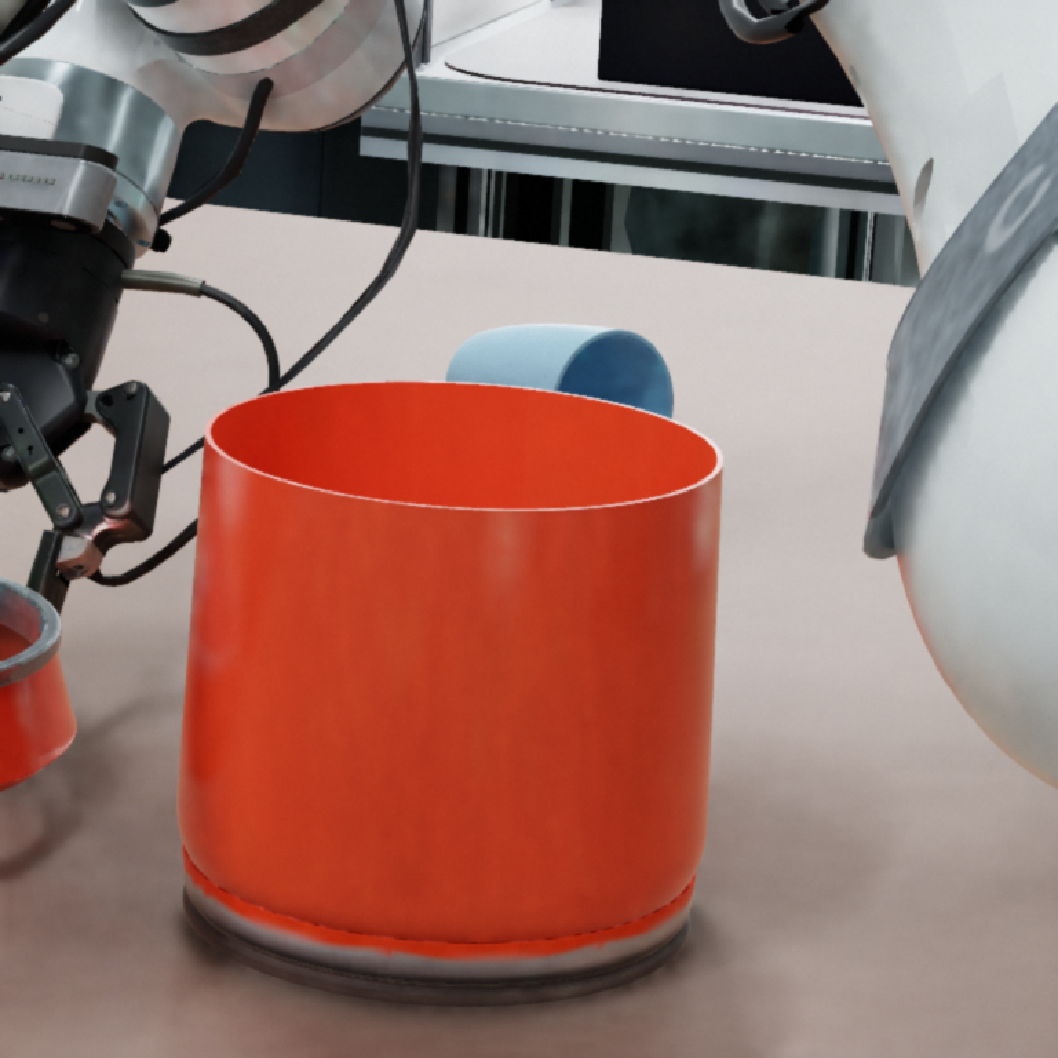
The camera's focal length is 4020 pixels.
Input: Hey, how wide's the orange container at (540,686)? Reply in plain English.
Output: For the orange container at (540,686), the width is 0.18 m.
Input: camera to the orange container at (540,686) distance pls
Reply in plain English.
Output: In this image, the depth of the orange container at (540,686) is roughly 1.31 m.
